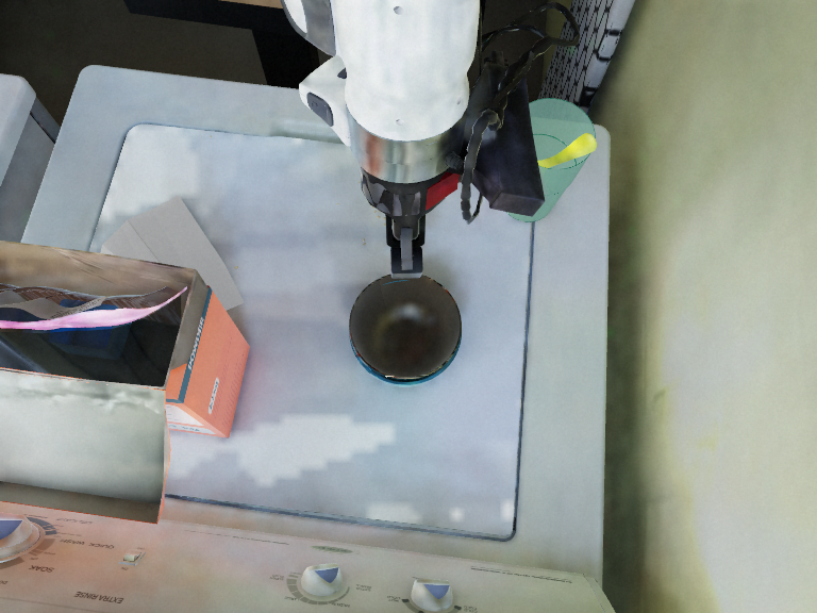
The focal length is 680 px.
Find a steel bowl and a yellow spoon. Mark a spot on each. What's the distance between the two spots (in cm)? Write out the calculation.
Steel bowl: at (415, 341), depth ~ 75.1 cm
Yellow spoon: at (583, 144), depth ~ 68.6 cm
Offset across the image ~ 26.4 cm
Depth offset = 75.1 - 68.6 = 6.5 cm
Distance = sqrt(offset across the image**2 + depth offset**2) = sqrt(26.4**2 + 6.5**2) = 27.2 cm
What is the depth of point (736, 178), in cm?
59.8
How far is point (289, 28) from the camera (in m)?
1.116
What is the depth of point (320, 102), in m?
0.509
